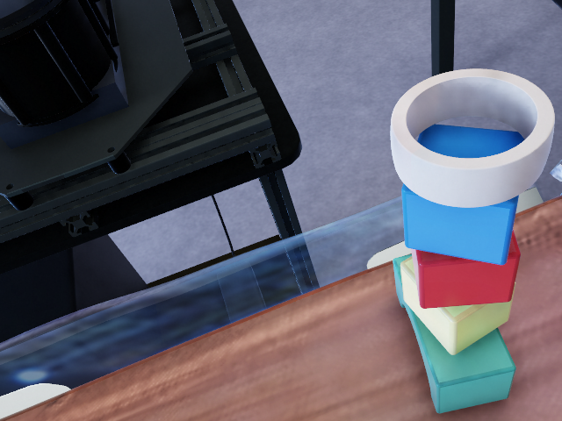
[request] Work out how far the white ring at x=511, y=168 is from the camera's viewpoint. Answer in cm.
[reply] ~13.0 centimeters
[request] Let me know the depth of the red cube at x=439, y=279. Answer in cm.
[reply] ~17.3 centimeters
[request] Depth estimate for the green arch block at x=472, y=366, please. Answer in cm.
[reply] ~20.1 centimeters
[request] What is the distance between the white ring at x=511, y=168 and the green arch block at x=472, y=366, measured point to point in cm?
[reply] ~10.0 centimeters
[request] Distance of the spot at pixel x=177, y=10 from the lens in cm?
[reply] ~56.5 centimeters
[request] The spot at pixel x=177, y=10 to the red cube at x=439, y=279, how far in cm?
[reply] ~48.5 centimeters
